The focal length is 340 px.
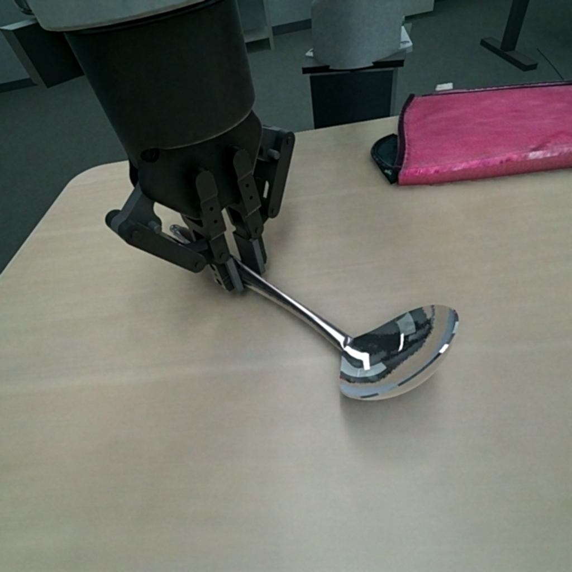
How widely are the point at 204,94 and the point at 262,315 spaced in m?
0.155

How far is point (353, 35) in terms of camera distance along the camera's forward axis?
53.3cm

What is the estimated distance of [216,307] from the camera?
0.270 meters

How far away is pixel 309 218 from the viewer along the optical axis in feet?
1.066

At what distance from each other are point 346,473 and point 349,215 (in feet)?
0.717

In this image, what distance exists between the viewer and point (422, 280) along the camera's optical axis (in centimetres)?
25.6

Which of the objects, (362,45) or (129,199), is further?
(362,45)

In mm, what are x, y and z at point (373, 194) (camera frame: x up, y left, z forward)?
(90, -87, 334)

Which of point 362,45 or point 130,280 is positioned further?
point 362,45

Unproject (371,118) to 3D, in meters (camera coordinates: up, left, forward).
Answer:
(0.303, -0.154, 0.611)

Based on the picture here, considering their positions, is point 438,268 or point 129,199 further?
point 438,268

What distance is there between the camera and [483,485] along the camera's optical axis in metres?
0.167

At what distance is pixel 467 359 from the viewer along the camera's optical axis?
0.210 meters

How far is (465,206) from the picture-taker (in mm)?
301

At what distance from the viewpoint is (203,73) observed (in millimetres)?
139

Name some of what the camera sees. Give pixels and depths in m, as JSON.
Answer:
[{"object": "silver utensil", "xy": [419, 333], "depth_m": 0.195}, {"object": "pink cloth", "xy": [467, 135], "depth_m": 0.339}]

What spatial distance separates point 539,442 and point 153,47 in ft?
0.833

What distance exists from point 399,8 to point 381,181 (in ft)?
1.251
